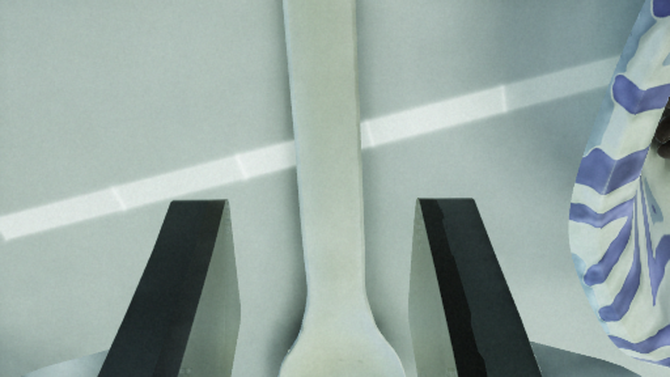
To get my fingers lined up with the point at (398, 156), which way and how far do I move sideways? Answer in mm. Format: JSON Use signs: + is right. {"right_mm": 15}
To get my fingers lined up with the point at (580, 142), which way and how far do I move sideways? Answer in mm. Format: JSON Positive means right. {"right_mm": 56}
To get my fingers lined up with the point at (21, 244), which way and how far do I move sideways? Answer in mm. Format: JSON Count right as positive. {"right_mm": -73}
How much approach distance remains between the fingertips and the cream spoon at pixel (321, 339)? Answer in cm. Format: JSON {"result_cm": 5.1}
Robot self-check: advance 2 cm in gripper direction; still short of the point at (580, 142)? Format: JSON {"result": true}
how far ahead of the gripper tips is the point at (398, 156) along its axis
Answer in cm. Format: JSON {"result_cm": 5.4}
